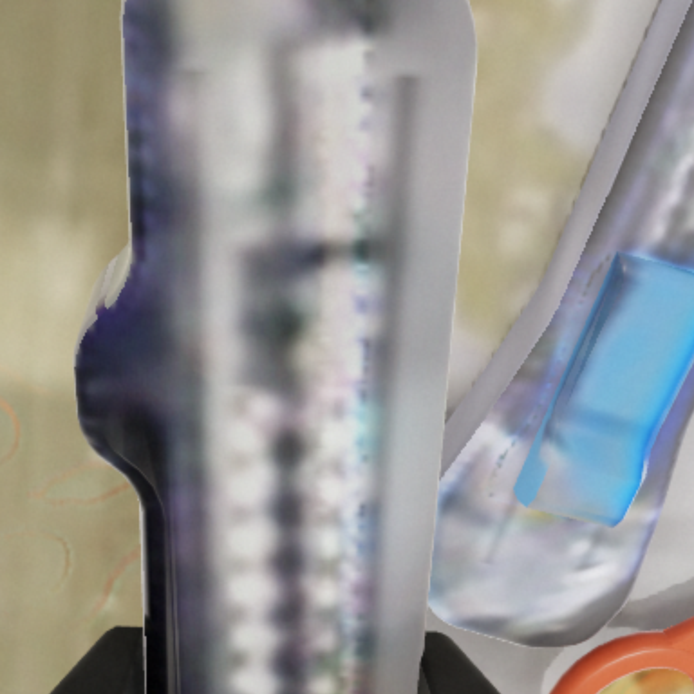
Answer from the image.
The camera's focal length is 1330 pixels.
How far would I have to move to get from the surface at (250, 239) to the surface at (429, 519) in a straight line in inches? Reply in plain English.
About 1.0 inches.
If I drew a straight line from the surface at (221, 564) to the surface at (411, 450), how long would it be in inches? Reply in plain English.
0.7 inches or so.
Tell me if the surface at (429, 519) is nearer to the camera than 1.6 inches.
Nope.
Find the distance between the surface at (371, 22) and the surface at (517, 638). I need it in inches. Reply in plain English.
Looks like 5.1 inches.
The surface at (517, 638) and the surface at (349, 286): which one is nearer to the camera? Reply in plain English.
Looks like the surface at (349, 286).
How far off is the surface at (371, 22) from whoever took this picture in inches? Reply in plain English.
About 3.2 inches from the camera.
What's the camera depth reading for the surface at (411, 450) in inches? Reply in plain English.
About 3.7 inches.
Let me know the depth of the surface at (221, 564). I need it in inches. Reply in plain English.
3.9 inches from the camera.
